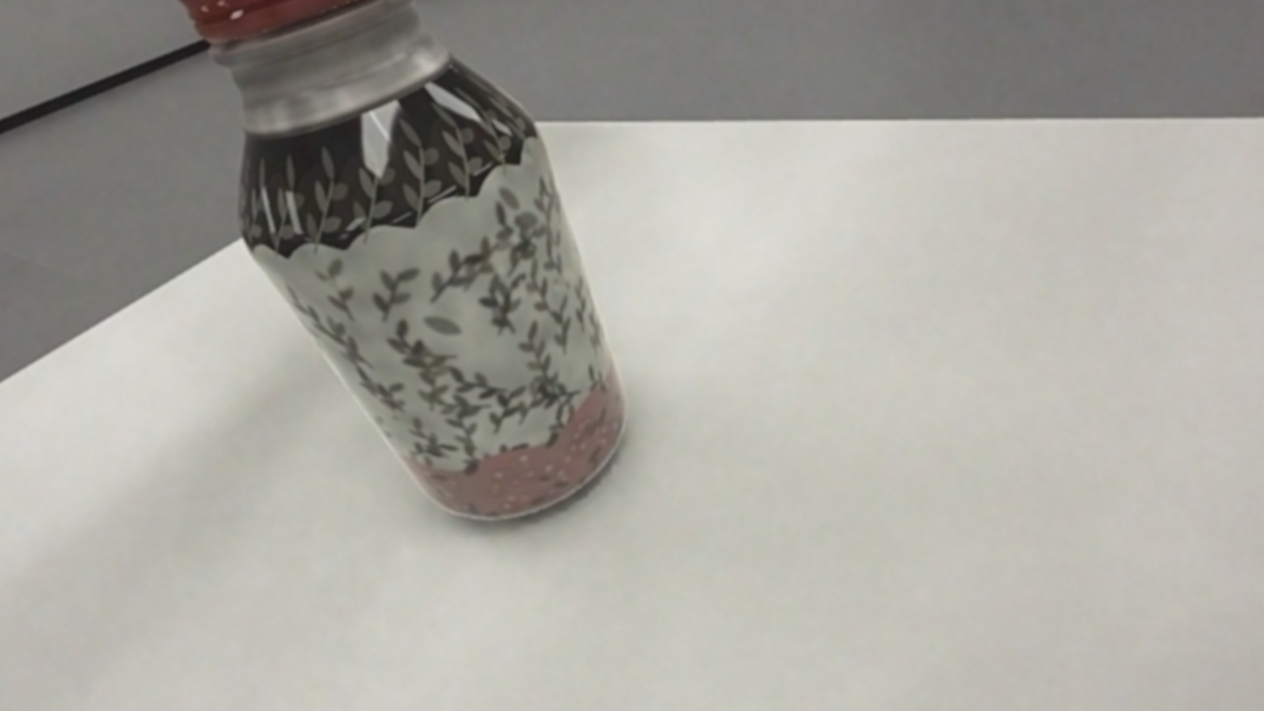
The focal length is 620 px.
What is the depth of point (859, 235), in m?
0.231
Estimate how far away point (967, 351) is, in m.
0.176
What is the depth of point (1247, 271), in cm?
17.3
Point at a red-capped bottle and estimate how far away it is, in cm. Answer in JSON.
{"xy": [401, 191], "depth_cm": 10.7}
